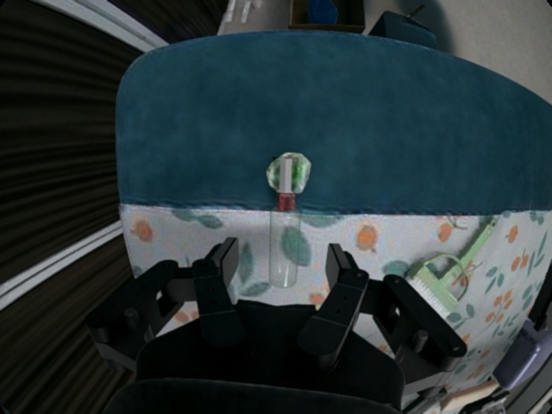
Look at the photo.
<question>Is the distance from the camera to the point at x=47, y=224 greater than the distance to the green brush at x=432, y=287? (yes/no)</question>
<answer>Yes.</answer>
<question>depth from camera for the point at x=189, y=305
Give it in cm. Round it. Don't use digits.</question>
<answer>Twenty-six centimetres.</answer>
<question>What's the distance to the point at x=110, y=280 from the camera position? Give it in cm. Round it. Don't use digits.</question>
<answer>Sixty-four centimetres.</answer>
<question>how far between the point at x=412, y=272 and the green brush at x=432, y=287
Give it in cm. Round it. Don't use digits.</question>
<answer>Four centimetres.</answer>
